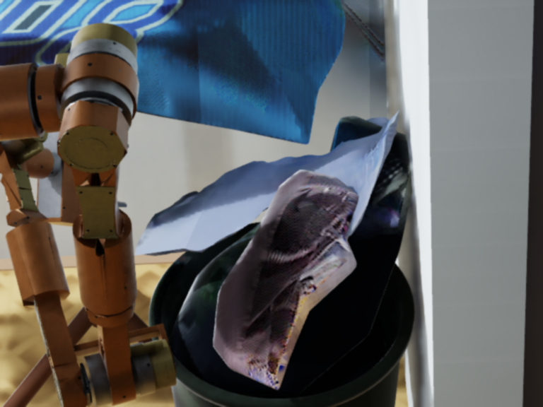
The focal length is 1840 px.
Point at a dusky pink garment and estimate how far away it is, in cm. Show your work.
Pixel: (273, 269)
Endpoints: (233, 370), (343, 183)
Span in pixels = sqrt((343 - 233)**2 + (370 - 183)**2) = 217 px
Physical span ~ 31.3 cm
Distance = focal length * physical span / span in pixels = 1840 * 31.3 / 217 = 265.4 cm
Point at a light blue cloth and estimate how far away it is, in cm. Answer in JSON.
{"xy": [248, 192], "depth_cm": 273.3}
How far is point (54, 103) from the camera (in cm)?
197.6
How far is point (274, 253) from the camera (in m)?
2.57
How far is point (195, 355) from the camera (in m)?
2.70
